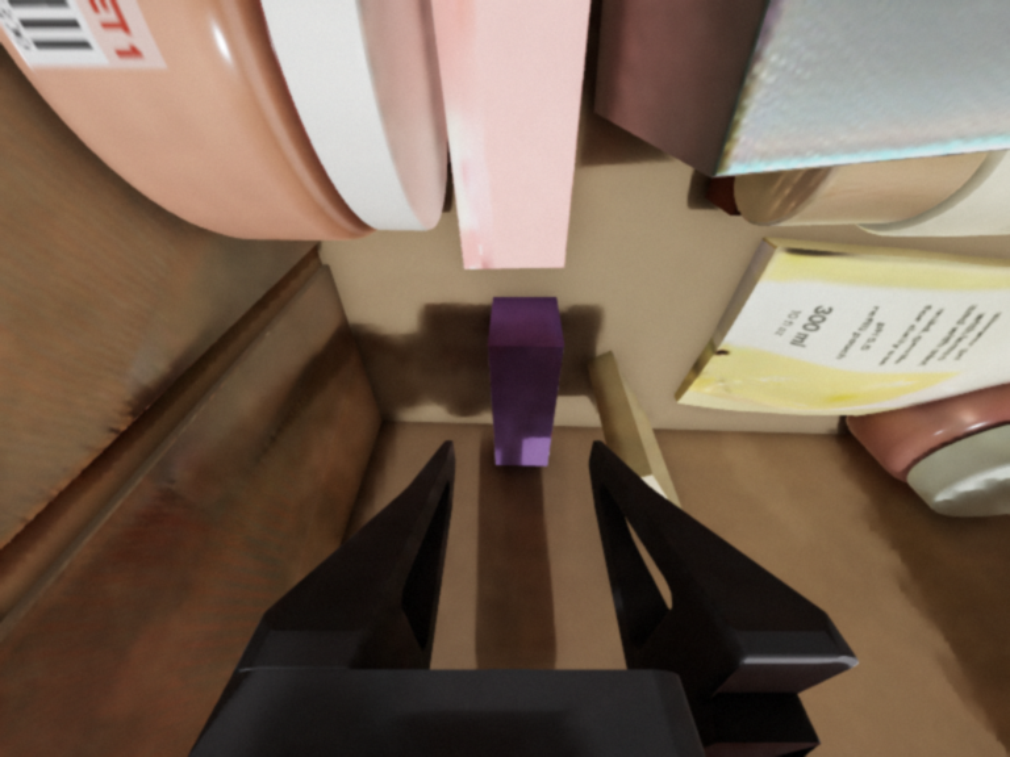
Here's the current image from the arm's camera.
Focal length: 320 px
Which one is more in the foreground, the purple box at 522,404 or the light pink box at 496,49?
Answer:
The light pink box.
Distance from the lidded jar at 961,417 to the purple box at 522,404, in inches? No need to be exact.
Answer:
10 inches.
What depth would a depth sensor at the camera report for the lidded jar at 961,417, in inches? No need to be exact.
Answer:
7 inches.
